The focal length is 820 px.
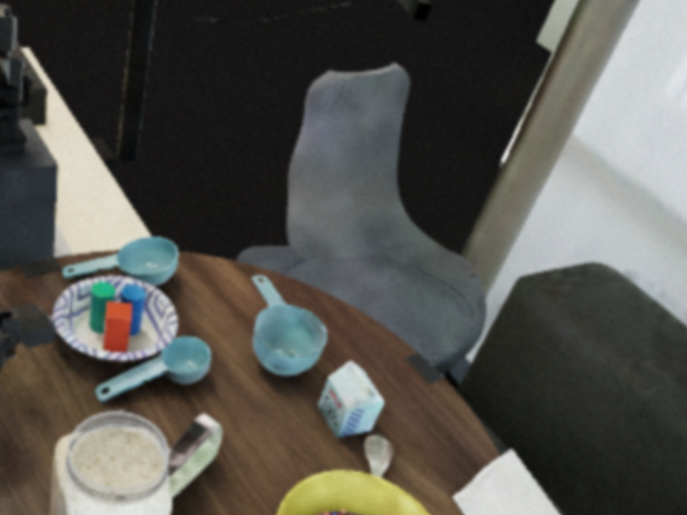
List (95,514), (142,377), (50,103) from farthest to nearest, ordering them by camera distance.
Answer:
(50,103) > (142,377) > (95,514)

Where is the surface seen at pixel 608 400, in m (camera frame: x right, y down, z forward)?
(0.550, 0.307, 1.823)

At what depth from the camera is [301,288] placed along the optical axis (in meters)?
1.16

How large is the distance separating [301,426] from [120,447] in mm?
293

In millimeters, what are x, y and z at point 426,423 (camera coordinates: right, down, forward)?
(99, 203, 1017)

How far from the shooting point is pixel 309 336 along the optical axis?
1042 millimetres

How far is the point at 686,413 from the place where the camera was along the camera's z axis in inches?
67.81

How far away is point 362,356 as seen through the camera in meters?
1.08

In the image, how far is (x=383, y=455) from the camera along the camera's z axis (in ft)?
3.12

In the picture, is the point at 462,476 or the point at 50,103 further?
the point at 50,103

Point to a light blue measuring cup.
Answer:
(298, 349)

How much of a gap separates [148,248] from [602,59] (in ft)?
4.87

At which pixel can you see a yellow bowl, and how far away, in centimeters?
[345, 491], 84.4 centimeters

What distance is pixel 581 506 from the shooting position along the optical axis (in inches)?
75.28

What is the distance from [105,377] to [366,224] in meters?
1.57

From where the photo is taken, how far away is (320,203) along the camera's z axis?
2416 millimetres

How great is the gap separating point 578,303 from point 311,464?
115.1cm

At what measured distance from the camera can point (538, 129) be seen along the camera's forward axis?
2.38m
